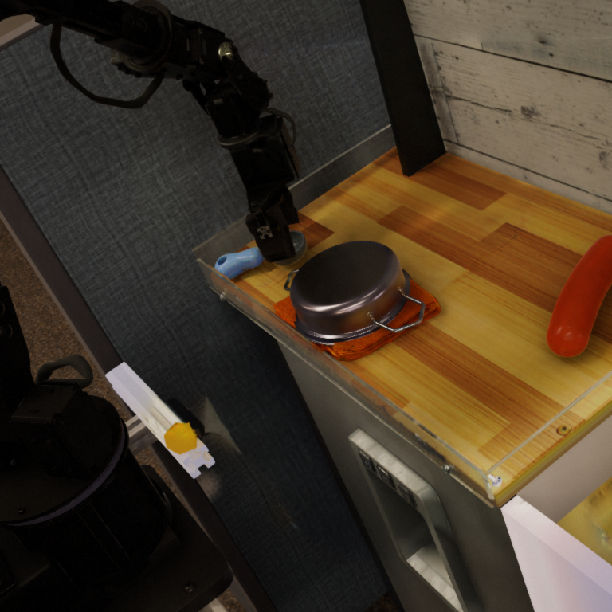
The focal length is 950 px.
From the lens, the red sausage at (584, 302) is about 62.7 cm away.
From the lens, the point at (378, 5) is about 79.1 cm away.
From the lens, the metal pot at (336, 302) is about 69.7 cm away.
